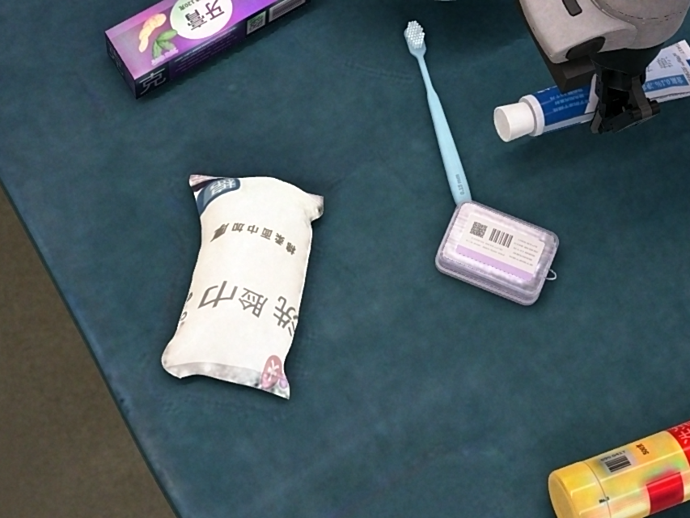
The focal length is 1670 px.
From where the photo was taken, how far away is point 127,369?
4.598ft

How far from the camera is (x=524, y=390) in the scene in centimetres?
141.4

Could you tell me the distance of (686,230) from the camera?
148.0cm

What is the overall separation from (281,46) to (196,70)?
0.081 metres

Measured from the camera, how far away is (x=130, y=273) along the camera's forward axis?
143.5 cm

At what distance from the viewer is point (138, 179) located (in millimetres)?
1470

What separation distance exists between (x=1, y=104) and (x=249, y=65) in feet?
0.738

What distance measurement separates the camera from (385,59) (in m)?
1.530

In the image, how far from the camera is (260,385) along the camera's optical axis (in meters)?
1.392

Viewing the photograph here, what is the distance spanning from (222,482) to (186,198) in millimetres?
258

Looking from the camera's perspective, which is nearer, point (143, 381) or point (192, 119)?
point (143, 381)

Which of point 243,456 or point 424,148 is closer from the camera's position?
point 243,456

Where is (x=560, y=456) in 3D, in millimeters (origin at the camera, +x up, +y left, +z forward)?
(-165, -179, 1393)

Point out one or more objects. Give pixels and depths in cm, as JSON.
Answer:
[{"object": "purple soap box", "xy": [476, 229], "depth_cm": 144.1}, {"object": "toothbrush", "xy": [461, 188], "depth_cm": 147.5}, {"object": "white packaged bag", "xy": [272, 239], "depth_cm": 140.9}]

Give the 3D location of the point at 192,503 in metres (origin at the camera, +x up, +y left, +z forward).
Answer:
(-0.198, 0.124, 1.360)

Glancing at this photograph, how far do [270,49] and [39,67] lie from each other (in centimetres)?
20.9

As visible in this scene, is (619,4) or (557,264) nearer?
(619,4)

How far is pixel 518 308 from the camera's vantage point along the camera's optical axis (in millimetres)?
1442
